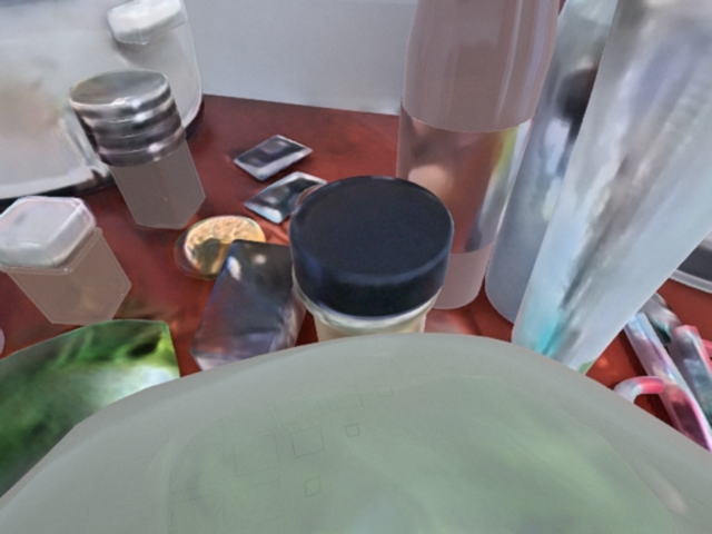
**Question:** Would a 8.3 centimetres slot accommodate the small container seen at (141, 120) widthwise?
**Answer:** Yes.

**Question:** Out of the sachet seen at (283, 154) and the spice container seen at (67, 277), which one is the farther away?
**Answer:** The sachet.

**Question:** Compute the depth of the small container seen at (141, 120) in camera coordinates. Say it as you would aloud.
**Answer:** Twenty-five centimetres.

